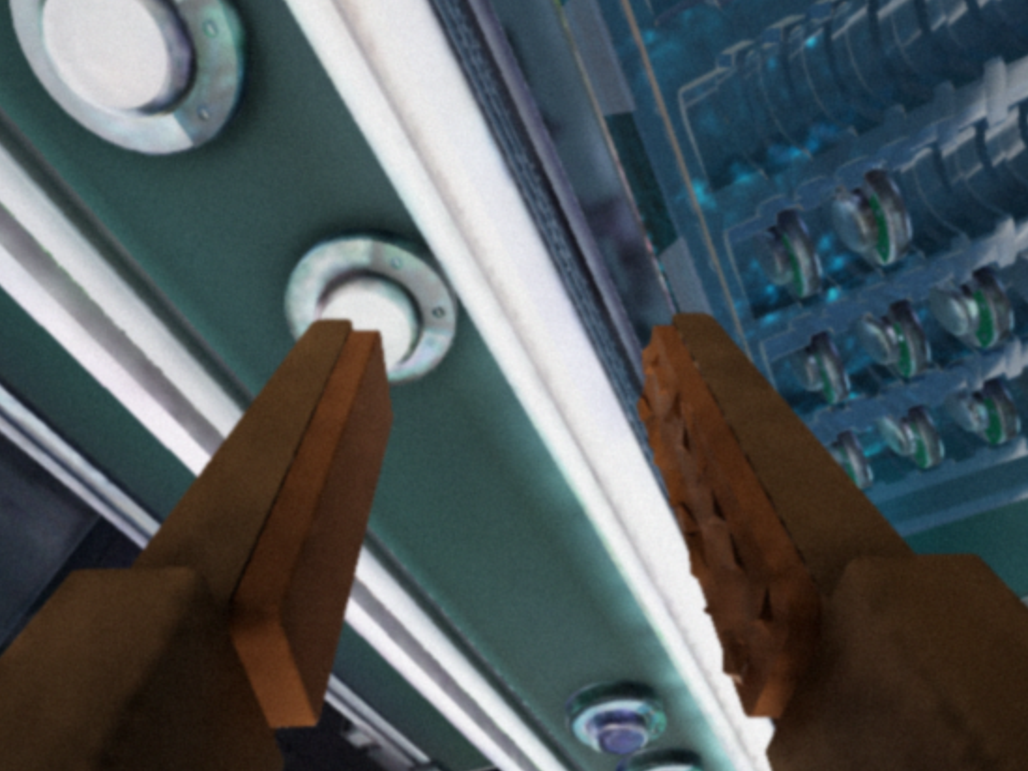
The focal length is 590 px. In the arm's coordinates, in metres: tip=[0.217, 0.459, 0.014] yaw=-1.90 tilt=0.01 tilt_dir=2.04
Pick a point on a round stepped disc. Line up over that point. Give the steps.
Round stepped disc: at (787, 238)
Where the gripper would land: (508, 225)
Gap right in the picture ≈ 0.083 m
Gap up in the picture ≈ -0.028 m
Picture right, in the arm's axes = (cos(yaw), sin(yaw)) = (cos(-1.90), sin(-1.90)) = (-0.323, -0.946)
Picture up, in the arm's axes = (-sin(yaw), cos(yaw)) = (0.946, -0.323)
Move = gap right × picture right + gap up × picture up = 0.083 × (-0.323, -0.946) + (-0.028) × (0.946, -0.323) = (-0.053, -0.069) m
New position = tip + move = (0.217, 0.459) + (-0.053, -0.069) = (0.164, 0.390) m
Length of the move = √((-0.053)² + (-0.069)²) = 0.087 m
Lined up before the move (within 0.02 m)? 0.087 ≥ 0.02, so no
